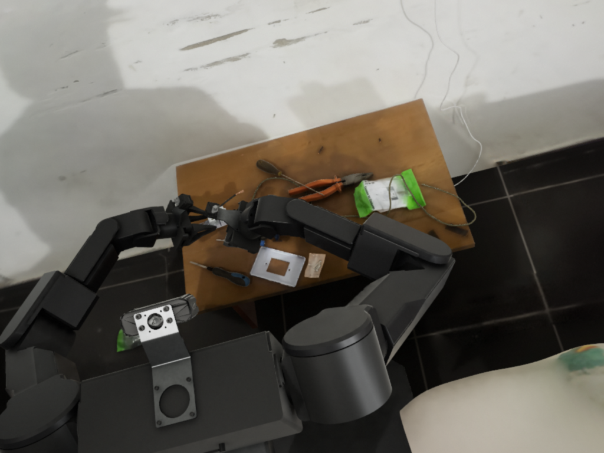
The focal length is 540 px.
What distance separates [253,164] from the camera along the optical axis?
57.00 inches

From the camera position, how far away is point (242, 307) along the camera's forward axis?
5.236 feet

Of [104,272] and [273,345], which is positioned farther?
[104,272]

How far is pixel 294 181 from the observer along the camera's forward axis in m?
1.40

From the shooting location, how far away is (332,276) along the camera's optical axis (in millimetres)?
1254

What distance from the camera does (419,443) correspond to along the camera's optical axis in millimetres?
916

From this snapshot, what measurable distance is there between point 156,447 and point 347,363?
24.9 cm

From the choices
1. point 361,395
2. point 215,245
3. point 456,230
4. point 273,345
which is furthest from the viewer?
point 215,245

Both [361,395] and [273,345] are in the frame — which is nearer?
[361,395]

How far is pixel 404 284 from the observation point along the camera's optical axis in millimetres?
869

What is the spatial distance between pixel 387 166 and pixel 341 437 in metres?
0.67

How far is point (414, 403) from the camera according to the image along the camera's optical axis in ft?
3.16

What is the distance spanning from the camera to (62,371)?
0.85 metres

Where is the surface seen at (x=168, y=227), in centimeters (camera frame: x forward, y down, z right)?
(120.6, 0.3, -29.6)

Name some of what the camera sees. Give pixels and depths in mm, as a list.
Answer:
- white faceplate (256,272): 1297 mm
- orange handled pliers (342,183): 1346 mm

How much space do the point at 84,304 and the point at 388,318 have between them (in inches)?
25.06

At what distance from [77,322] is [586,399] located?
0.93m

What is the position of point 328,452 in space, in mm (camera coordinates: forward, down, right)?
(1279, 532, 62)
